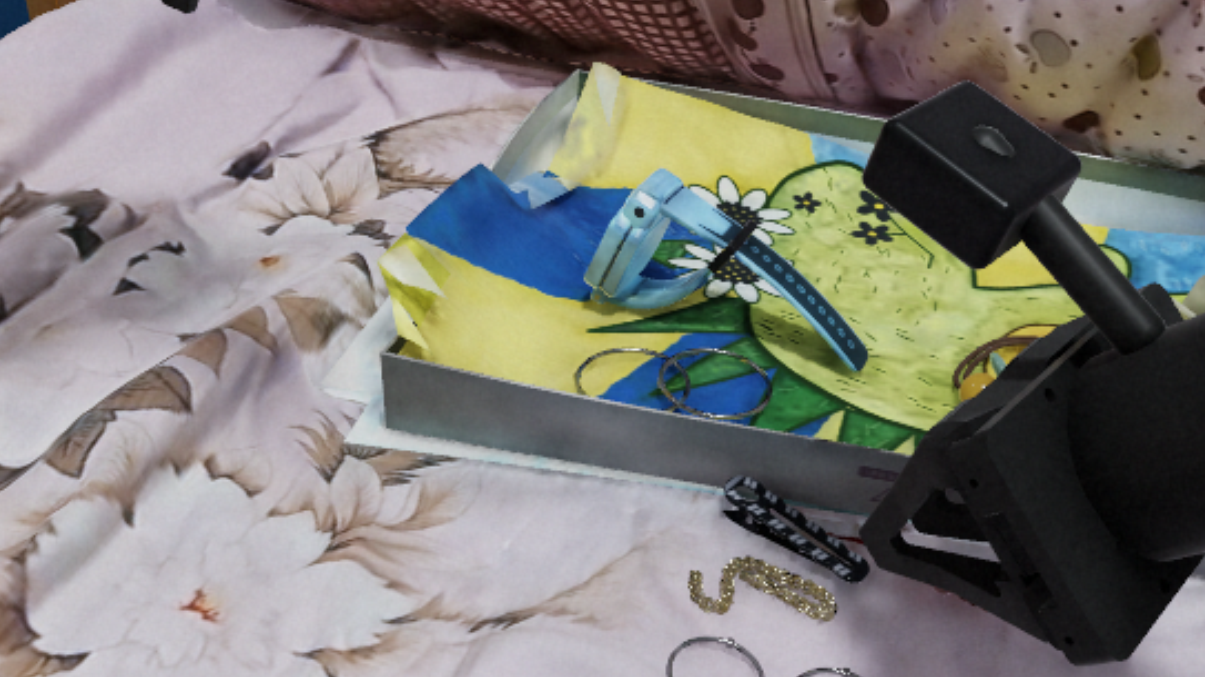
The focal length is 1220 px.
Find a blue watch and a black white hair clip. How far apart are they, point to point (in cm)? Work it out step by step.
Blue watch: pixel (644, 225), depth ~ 50.0 cm
Black white hair clip: pixel (762, 518), depth ~ 42.8 cm
Offset in the image plane ~ 11.8 cm
Depth offset = 50.0 - 42.8 = 7.2 cm
Straight-line distance = sqrt(offset in the image plane**2 + depth offset**2) = sqrt(11.8**2 + 7.2**2) = 13.8 cm
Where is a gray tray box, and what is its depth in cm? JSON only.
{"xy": [868, 476], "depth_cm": 43.1}
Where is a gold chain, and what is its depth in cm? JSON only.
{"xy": [822, 595], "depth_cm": 40.9}
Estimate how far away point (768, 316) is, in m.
0.540
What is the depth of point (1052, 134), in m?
0.644
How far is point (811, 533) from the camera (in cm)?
42.9
